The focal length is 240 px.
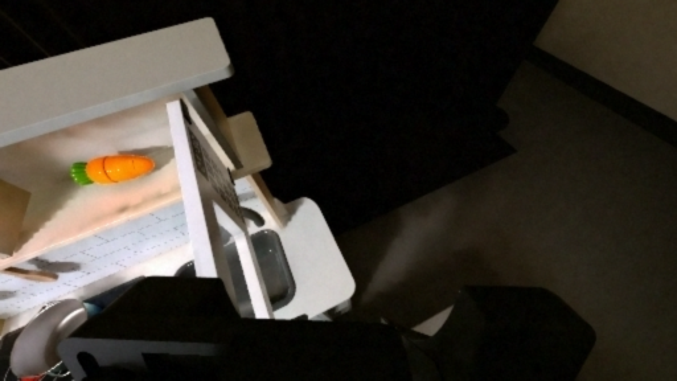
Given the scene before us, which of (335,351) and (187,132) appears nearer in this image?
(335,351)

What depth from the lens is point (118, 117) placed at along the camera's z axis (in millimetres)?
302

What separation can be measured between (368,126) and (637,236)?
4.494 feet

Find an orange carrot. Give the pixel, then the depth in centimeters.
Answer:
(119,171), 30.6 centimeters

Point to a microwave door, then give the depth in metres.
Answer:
(199, 175), 0.184 metres

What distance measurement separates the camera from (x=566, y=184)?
1.204 meters

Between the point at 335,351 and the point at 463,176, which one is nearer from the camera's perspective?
the point at 335,351

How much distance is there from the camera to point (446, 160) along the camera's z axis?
132.2 centimetres

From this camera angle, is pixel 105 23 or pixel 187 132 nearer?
pixel 187 132

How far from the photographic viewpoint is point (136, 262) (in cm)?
53.7

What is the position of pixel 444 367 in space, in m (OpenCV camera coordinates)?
(0.028, 0.046, 0.061)

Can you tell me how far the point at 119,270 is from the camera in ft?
1.748

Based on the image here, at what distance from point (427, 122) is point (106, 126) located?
1505 mm

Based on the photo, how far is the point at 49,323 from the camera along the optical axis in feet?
1.512

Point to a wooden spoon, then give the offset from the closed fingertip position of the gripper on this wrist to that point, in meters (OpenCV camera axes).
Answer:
(36, 278), offset (-0.545, 0.074, 0.272)

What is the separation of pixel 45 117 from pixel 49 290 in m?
0.527

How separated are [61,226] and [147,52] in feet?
0.813

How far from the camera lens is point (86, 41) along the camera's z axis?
746 millimetres

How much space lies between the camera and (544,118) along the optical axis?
57.30 inches

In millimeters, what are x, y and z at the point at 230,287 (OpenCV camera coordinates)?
(-70, 63, 153)
